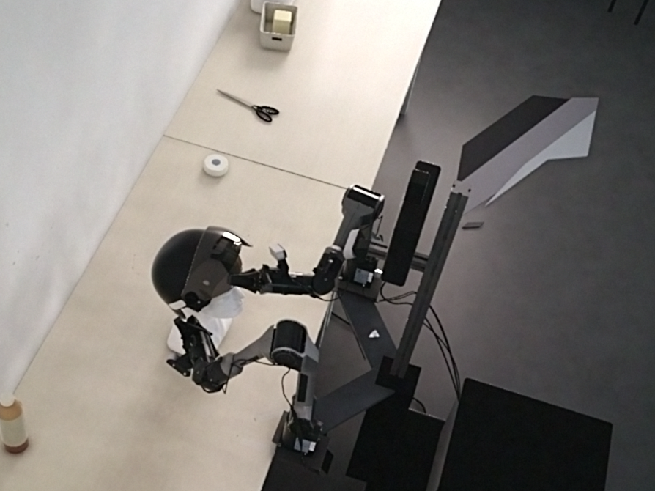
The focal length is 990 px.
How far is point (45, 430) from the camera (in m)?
2.508
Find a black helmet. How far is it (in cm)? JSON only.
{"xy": [187, 260], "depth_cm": 240.4}
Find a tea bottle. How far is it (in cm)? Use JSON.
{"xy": [15, 428], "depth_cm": 236.6}
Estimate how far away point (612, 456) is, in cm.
354.9
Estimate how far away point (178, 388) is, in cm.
262.8
